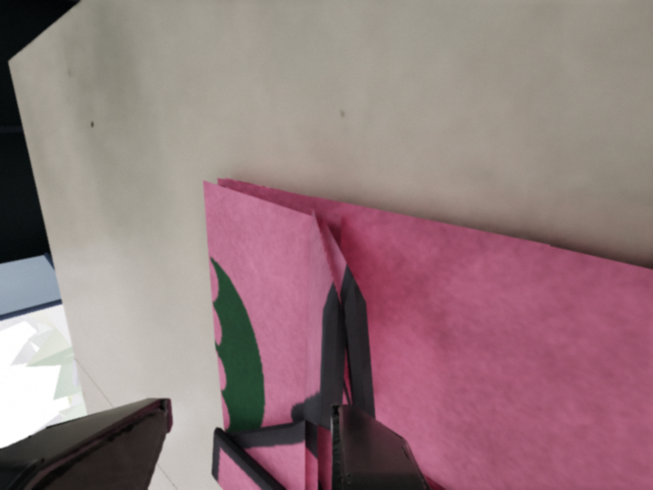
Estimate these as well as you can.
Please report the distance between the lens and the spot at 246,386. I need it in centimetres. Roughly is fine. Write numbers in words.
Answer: twenty centimetres
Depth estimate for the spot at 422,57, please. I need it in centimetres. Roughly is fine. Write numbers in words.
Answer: twelve centimetres
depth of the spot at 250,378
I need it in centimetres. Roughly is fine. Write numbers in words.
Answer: twenty centimetres
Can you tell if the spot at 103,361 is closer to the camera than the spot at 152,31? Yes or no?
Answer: no
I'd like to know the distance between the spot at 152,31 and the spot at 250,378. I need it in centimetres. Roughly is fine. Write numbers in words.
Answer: nineteen centimetres
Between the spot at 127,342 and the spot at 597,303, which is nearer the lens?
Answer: the spot at 597,303
